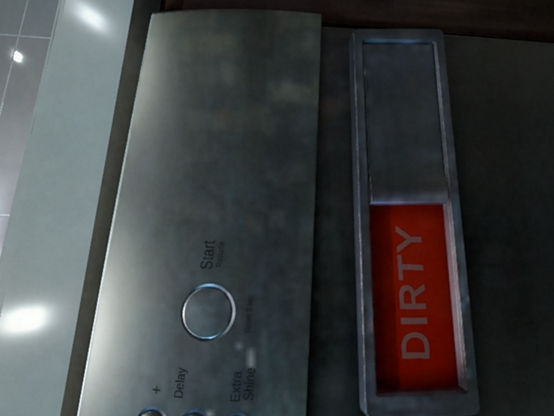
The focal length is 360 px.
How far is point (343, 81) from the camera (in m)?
0.195
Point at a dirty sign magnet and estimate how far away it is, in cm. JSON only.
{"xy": [407, 316], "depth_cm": 15.8}
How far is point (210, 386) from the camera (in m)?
0.141
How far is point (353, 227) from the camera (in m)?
0.174
